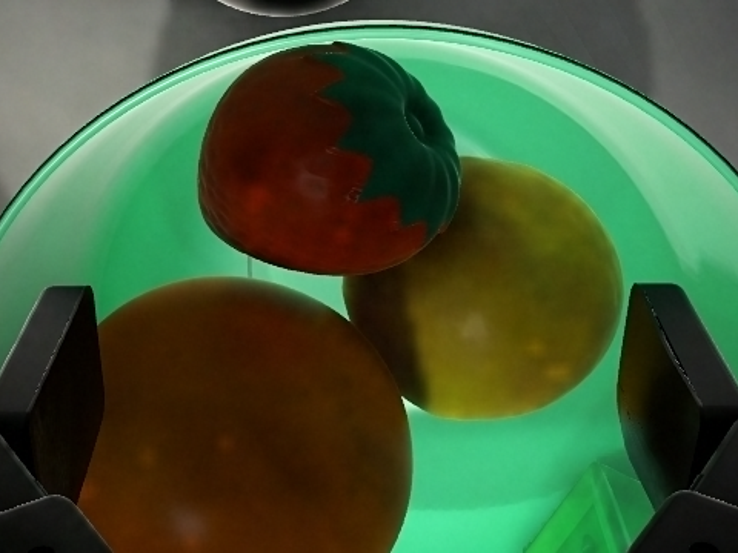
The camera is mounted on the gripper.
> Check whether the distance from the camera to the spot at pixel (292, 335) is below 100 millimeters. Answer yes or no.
no
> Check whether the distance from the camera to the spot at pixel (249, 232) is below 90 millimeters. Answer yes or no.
no
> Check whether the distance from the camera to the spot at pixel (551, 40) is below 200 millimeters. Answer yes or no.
no
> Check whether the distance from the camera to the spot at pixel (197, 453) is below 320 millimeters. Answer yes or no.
yes
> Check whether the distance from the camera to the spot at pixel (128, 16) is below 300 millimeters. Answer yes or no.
yes
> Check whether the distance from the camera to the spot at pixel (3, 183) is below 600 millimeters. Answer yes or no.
yes
